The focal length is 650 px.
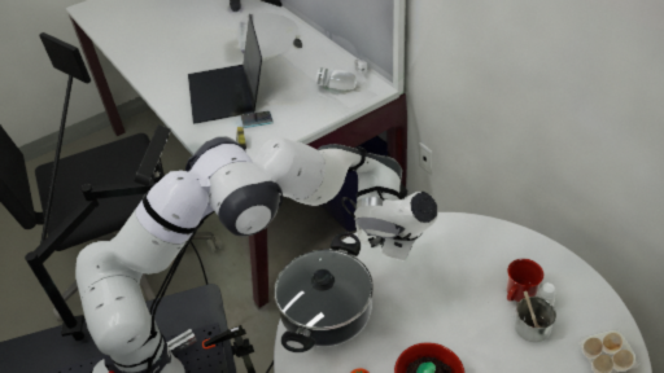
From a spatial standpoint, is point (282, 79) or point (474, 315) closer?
point (474, 315)

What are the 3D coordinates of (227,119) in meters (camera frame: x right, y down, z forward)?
(-0.377, -0.241, 2.347)

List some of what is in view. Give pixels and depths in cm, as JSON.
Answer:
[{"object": "laptop", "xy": [210, 93], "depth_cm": 244.6}, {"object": "red mug", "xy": [531, 279], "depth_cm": 172.7}, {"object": "glass pot lid", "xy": [314, 275], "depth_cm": 160.5}, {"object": "black pot", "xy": [293, 332], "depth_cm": 160.9}, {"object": "phone", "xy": [257, 118], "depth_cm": 232.5}]

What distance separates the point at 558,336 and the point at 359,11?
1.369 metres

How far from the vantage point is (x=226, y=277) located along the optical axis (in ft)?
9.117

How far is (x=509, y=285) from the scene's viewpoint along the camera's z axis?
1.689 meters

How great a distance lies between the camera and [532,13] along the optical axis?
1759 mm

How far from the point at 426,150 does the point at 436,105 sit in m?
0.236

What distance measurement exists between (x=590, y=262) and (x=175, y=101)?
1.558 meters

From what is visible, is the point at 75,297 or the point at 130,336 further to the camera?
the point at 75,297

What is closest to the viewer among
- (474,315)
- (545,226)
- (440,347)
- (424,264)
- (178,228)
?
(178,228)

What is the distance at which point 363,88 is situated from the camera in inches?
95.43

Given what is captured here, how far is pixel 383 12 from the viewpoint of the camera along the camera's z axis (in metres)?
2.282

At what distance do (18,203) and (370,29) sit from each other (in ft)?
4.504

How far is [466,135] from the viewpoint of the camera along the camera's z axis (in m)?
2.260

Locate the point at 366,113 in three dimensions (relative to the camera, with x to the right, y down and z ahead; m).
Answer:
(0.124, -0.265, 2.352)

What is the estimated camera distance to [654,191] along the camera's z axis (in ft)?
5.535

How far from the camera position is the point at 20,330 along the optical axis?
2.650 meters
